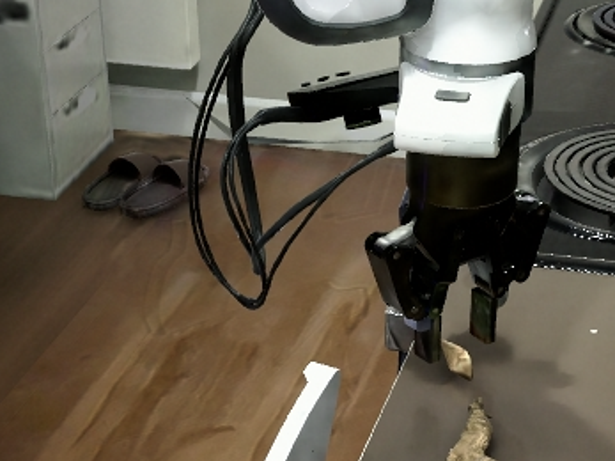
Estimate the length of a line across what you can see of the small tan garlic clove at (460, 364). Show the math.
Physical span ≈ 2.6 cm
Opposite edges: (453, 344), (465, 379)
Apparent span = √((465 - 453)² + (379 - 344)²) = 37 px
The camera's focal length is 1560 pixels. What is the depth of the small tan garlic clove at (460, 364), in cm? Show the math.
Depth = focal length × physical span / apparent span = 1560 × 2.6 / 37 = 109.6 cm
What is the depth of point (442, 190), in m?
1.001
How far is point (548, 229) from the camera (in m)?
1.315
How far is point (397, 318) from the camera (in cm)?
131.4
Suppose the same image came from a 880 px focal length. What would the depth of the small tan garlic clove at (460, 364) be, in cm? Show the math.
Depth = focal length × physical span / apparent span = 880 × 2.6 / 37 = 61.8 cm
